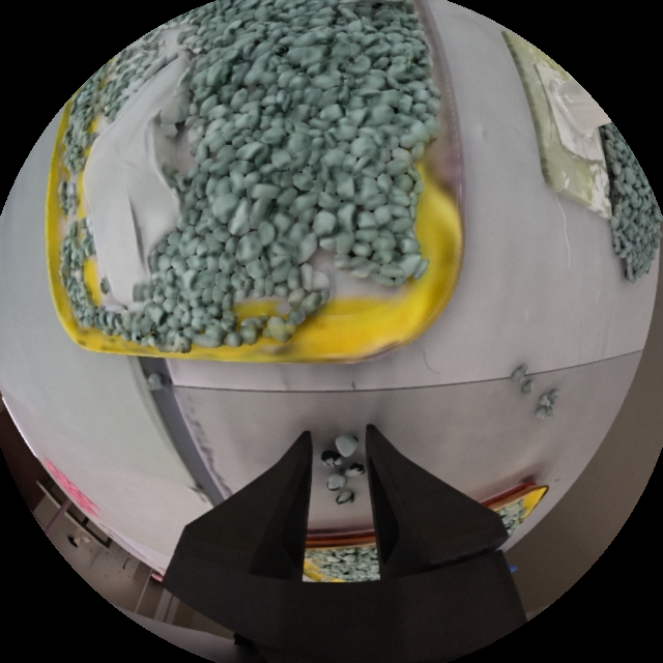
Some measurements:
[request] is point <160, 540> more distant from the lens than the green rectangular packet seen at <556, 180>
a: No
b: Yes
[reply] b: Yes
[request] Who's closer to the camera, point <277, 489> or point <269, 420>?
a: point <277, 489>
b: point <269, 420>
[reply] a: point <277, 489>
[request] How much greater is the camera distance to point <538, 307> than to point <461, 189>?
a: 13 mm
b: 25 mm
[reply] b: 25 mm
[request] What's the range from the camera to the white tissue seen at <120, 184>?
a: 54 mm
b: 117 mm
[reply] a: 54 mm
[request] Distance from point <538, 307> to the white tissue seen at <120, 184>?
a: 276 mm
b: 184 mm
[reply] b: 184 mm
[request] Next, the distance between the green rectangular packet seen at <556, 180> and point <160, 540>.
a: 599 mm
b: 1414 mm
c: 2173 mm
d: 921 mm
[reply] a: 599 mm
